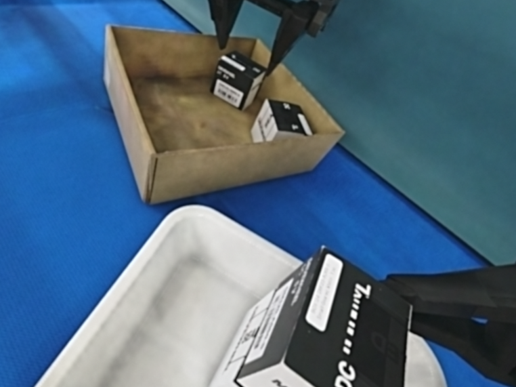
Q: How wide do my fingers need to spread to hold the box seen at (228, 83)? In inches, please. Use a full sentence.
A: The real-world width of the box seen at (228, 83) is close to 2.9 inches.
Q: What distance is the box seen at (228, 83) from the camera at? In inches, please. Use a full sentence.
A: In camera coordinates, the box seen at (228, 83) has a depth of 15.5 inches.
